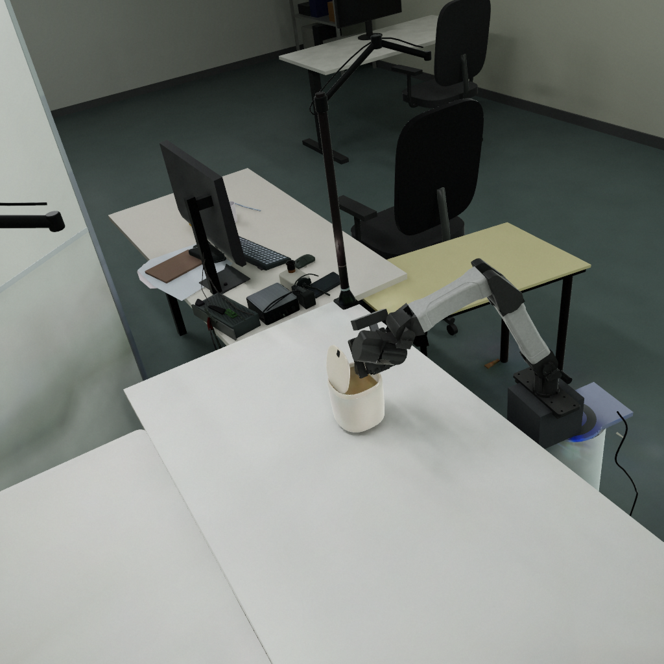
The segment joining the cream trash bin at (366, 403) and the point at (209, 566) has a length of 54cm.
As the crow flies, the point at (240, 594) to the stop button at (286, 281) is 128cm.
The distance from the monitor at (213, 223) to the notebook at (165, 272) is 37cm.
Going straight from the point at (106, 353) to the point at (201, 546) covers 119cm.
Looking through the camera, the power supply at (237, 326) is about 231cm away.
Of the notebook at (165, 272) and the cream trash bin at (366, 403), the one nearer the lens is the cream trash bin.
